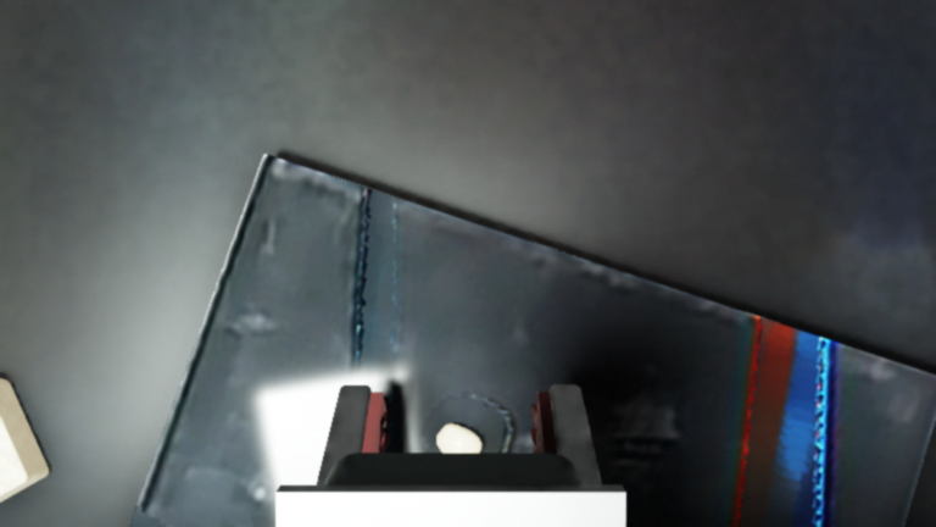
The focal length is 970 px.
pixel (x=374, y=338) left/right of gripper:
left
left/right shift for pixel (x=926, y=398) (cm; use signs: + is right):
9.2
left or right from the jaws to pixel (x=239, y=400):
left
approach-axis distance from the gripper tips to pixel (x=239, y=400) (cm):
1.9
